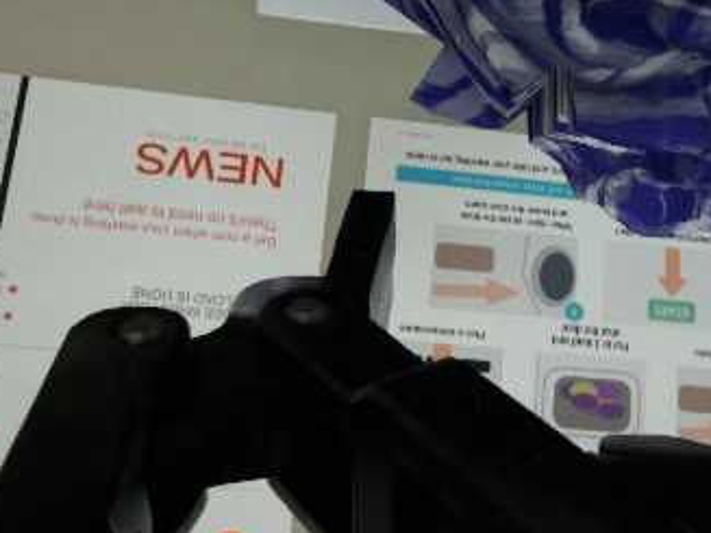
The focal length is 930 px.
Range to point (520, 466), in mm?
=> It's 82 mm away.
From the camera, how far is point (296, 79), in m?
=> 0.820 m from the camera.
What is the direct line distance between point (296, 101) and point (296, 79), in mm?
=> I get 20 mm.
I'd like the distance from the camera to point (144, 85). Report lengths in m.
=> It's about 0.814 m away.
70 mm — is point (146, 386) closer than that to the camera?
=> No.
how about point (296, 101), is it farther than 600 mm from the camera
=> Yes.
